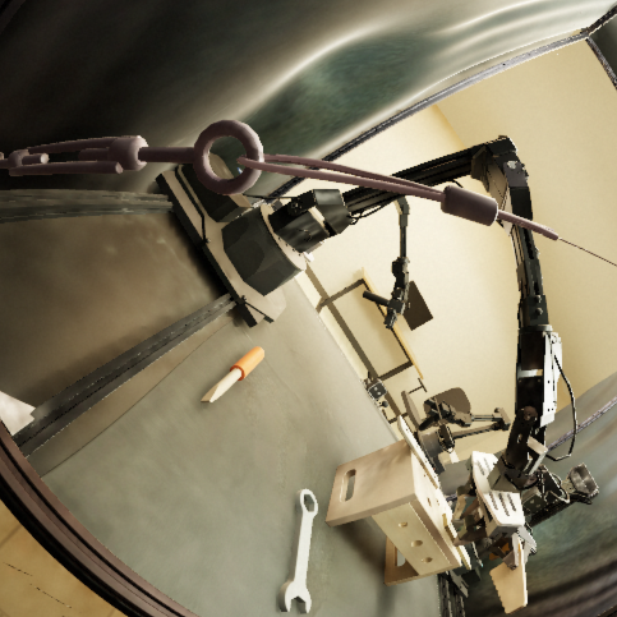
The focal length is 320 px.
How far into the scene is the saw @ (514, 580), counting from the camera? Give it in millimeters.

~281 millimetres

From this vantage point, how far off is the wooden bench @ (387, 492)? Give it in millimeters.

~343 millimetres

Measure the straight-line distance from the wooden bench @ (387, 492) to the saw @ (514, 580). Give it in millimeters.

~292 millimetres

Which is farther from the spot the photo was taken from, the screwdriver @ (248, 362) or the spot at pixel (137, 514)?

the screwdriver @ (248, 362)

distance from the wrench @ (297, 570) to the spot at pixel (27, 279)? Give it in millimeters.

~360 millimetres

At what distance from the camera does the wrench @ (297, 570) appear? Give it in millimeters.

~243 millimetres

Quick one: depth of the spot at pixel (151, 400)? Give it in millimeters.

~239 millimetres

